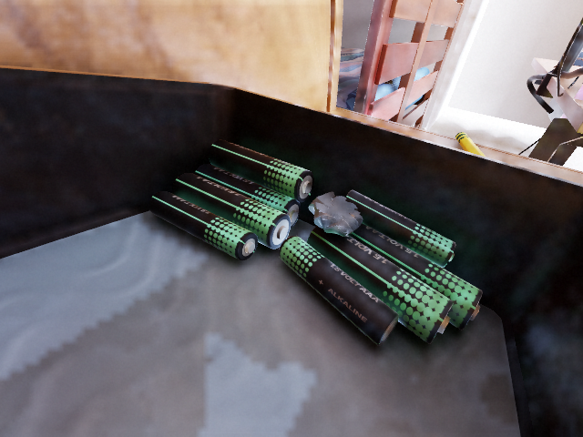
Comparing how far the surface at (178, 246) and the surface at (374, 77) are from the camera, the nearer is the surface at (178, 246).
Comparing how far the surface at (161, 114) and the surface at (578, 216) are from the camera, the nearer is the surface at (578, 216).
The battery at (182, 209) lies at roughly 9.9 centimeters from the camera.
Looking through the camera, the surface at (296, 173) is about 10.7 centimeters away.
